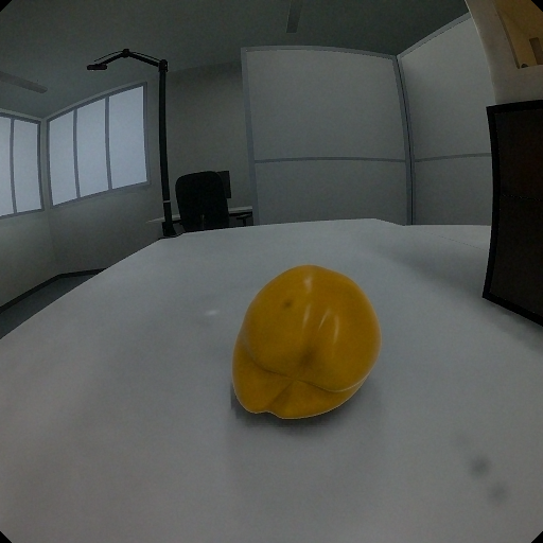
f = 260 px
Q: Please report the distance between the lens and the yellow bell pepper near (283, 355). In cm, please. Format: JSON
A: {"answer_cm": 10.1}
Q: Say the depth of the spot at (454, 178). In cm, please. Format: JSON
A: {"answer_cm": 102.3}
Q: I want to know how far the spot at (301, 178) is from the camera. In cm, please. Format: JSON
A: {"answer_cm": 136.0}
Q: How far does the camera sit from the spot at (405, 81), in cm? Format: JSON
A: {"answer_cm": 113.9}
